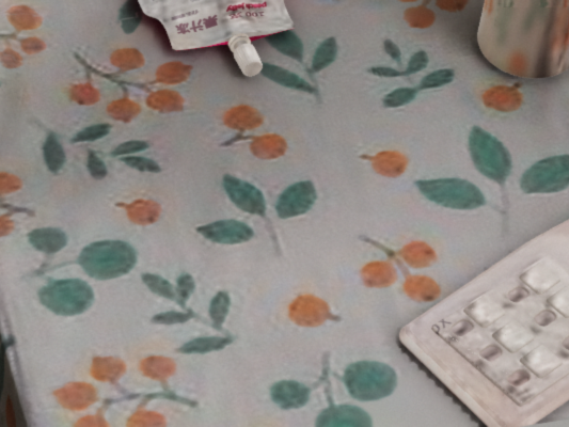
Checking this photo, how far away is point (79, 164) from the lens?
68.45 inches

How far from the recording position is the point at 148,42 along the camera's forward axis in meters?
1.816

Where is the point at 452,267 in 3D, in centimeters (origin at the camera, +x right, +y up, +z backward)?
(10.4, -3.4, -170.1)

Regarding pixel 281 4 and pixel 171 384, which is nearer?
pixel 171 384

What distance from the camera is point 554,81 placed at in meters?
1.815

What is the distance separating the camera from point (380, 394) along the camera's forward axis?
64.20 inches

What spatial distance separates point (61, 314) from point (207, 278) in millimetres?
94

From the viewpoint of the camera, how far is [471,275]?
5.568 ft

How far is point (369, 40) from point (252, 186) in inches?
6.20

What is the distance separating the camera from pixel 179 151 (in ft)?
5.748

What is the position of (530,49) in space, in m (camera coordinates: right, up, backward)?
(0.161, 0.107, -1.792)

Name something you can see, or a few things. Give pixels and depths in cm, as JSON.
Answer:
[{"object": "silver metal pitcher", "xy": [546, 50], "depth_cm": 179.3}]

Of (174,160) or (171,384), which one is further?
(174,160)

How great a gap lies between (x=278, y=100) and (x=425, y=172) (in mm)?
111

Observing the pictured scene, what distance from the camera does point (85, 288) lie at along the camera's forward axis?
1671 millimetres

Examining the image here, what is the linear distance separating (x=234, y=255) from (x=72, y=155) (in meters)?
0.131

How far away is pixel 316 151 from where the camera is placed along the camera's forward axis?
1.760 meters
